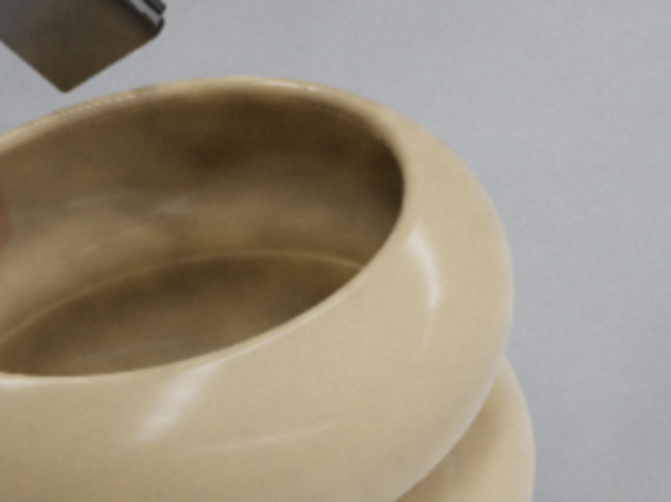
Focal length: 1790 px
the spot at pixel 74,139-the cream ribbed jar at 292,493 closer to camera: the cream ribbed jar at 292,493
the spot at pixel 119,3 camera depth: 26.3 cm
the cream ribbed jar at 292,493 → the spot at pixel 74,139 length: 10.2 cm
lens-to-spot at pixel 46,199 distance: 31.3 cm
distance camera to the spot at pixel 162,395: 22.8 cm
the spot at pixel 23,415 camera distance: 23.1 cm
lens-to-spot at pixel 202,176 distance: 31.7 cm
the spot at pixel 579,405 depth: 37.1 cm
